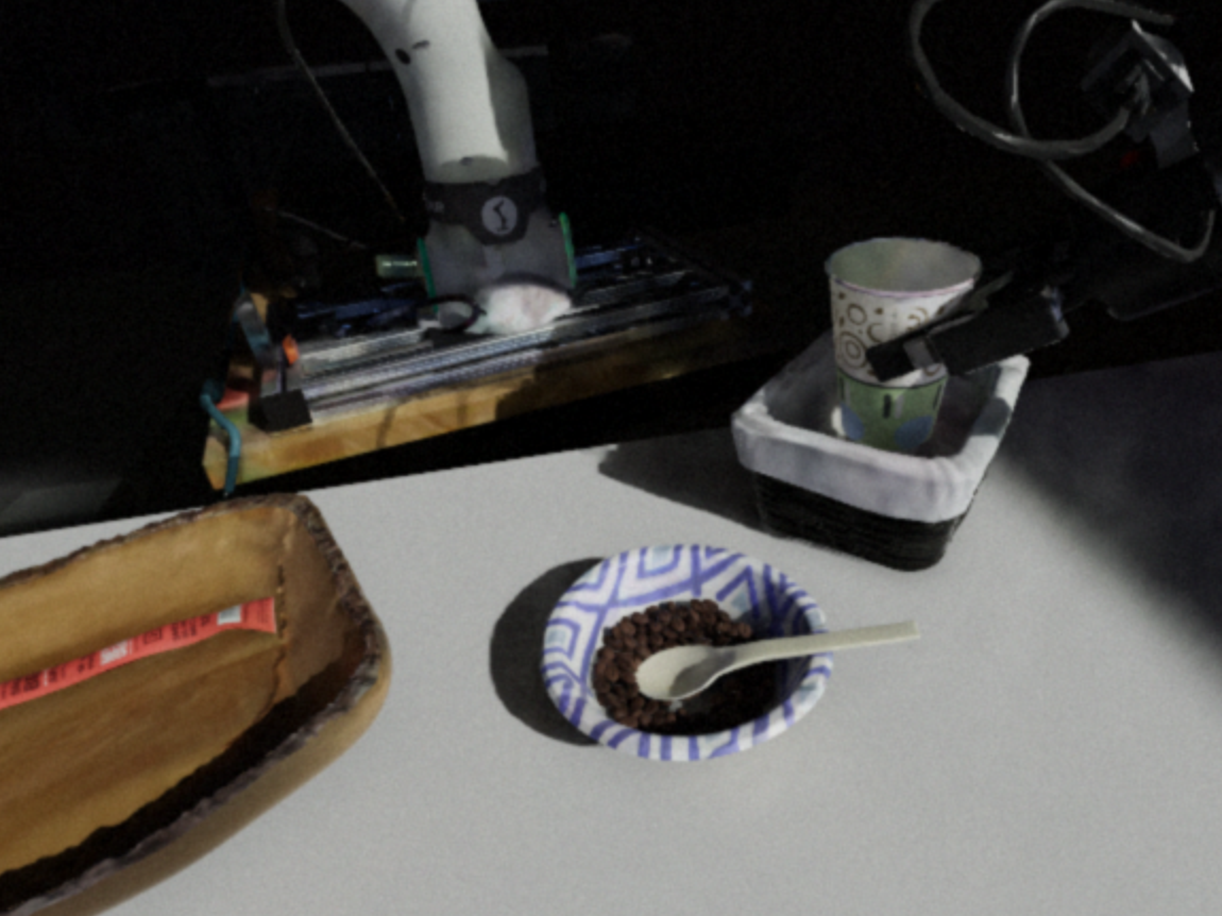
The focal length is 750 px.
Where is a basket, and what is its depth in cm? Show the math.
Pixel: (823, 515)
Opposite edges: (758, 512), (951, 536)
Apparent size = sqrt((951 - 758)^2 + (536 - 512)^2) = 194 px
True size ≈ 12.3 cm
Distance = focal length * true size / apparent size = 750 * 12.3 / 194 = 47.6 cm
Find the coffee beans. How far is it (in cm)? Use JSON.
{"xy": [611, 672], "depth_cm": 40.2}
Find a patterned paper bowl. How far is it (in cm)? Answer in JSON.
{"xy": [581, 606], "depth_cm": 42.2}
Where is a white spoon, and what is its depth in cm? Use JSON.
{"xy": [698, 664], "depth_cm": 40.4}
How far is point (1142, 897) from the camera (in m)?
0.30
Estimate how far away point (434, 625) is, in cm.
46.3
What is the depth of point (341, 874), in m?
0.33
